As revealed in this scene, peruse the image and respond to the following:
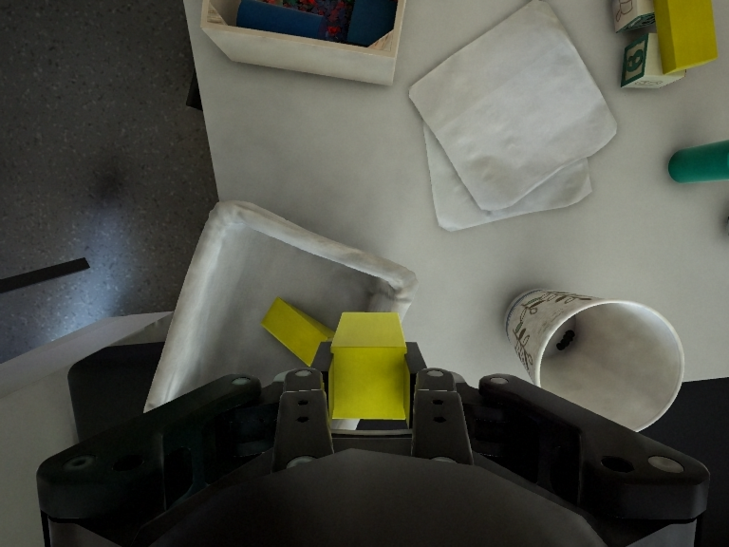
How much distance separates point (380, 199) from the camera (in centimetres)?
35.7

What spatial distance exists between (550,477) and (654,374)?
217 mm

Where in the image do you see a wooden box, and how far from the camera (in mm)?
[221, 29], 282 mm

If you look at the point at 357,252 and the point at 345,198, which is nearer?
the point at 357,252

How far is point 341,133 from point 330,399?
25.6 cm

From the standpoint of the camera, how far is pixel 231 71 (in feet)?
1.132

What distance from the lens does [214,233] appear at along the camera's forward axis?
276 millimetres

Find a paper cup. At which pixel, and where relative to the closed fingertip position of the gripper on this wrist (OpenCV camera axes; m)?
(597, 367), offset (0.175, 0.032, 0.141)

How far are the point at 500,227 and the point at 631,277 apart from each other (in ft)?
0.393

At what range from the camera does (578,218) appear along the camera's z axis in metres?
0.355

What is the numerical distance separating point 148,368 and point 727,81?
29.87 inches

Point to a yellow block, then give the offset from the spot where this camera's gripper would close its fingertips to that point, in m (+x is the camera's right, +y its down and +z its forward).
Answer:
[365,348], offset (-0.001, -0.011, -0.019)

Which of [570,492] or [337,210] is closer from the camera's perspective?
[570,492]

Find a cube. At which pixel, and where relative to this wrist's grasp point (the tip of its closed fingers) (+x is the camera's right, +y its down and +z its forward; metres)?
[644, 52], offset (0.201, -0.199, 0.128)

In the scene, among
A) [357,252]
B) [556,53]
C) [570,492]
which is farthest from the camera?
[556,53]

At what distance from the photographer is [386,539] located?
35 mm

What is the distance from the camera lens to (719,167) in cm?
29.5

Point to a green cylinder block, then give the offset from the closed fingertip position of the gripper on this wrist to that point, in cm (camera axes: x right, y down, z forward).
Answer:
[700, 169], offset (24.5, -11.5, 13.1)

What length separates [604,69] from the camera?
337mm

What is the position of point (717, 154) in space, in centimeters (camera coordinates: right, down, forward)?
(24.5, -8.3, 29.6)

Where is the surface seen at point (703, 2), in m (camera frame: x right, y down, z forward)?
(0.229, -0.183, 0.287)

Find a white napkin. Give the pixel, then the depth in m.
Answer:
[571, 184], 0.348 m

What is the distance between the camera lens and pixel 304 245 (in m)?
0.275
